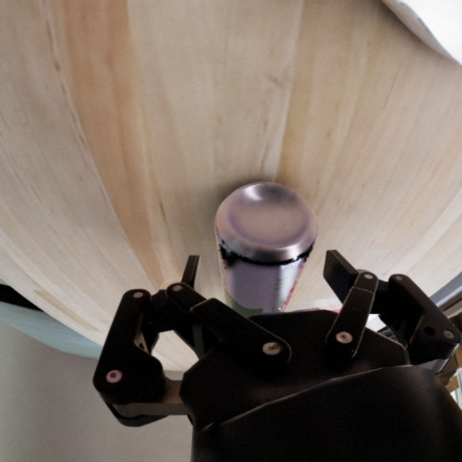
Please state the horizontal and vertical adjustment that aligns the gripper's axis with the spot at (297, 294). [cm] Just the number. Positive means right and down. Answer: 5.6, 8.2
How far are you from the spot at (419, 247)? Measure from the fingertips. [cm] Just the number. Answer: 17.9
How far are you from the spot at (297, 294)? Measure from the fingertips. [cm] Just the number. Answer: 12.0
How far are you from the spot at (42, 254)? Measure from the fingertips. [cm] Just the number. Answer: 20.8
